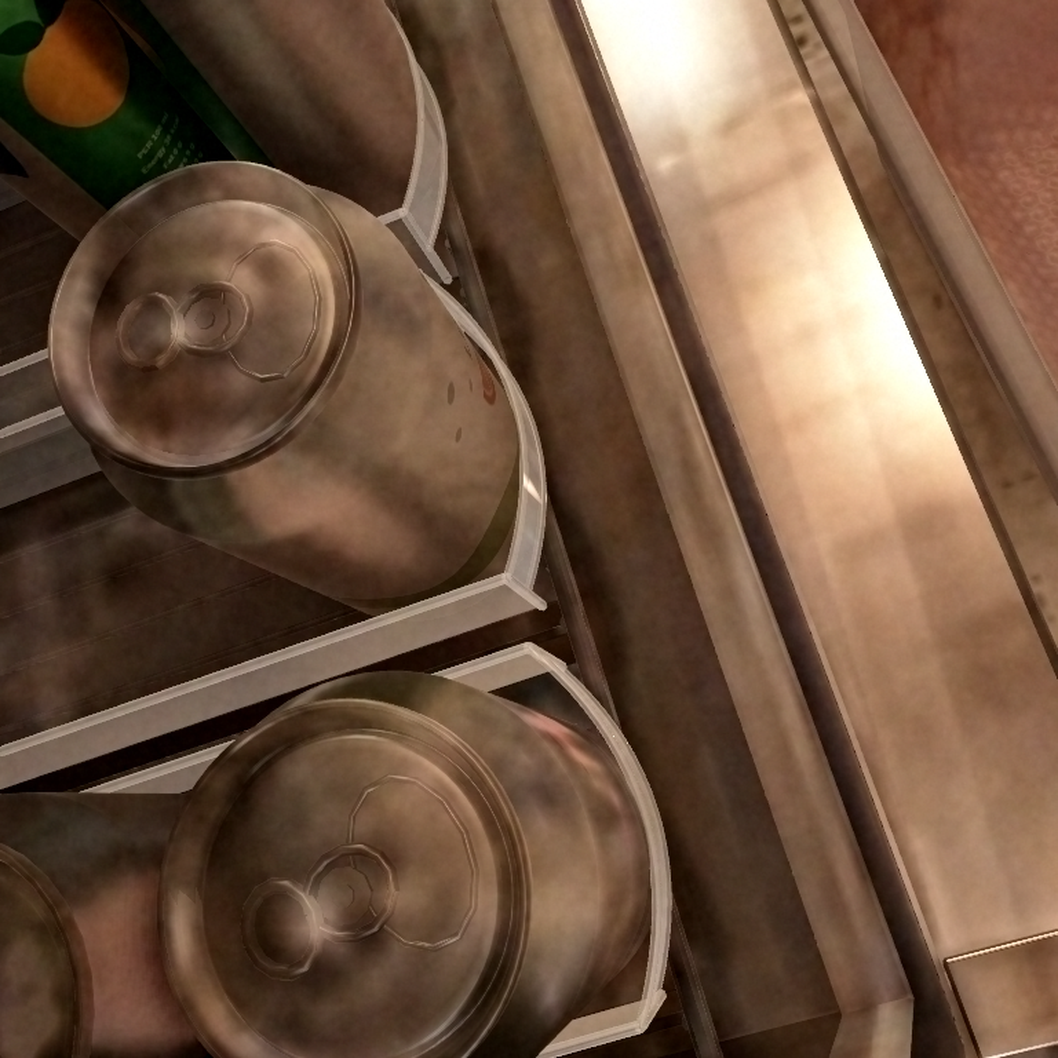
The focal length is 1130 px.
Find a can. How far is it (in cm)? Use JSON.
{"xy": [236, 362], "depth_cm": 18.1}
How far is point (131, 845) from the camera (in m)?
0.182
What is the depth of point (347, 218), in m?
0.188
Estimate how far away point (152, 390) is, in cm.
18.4
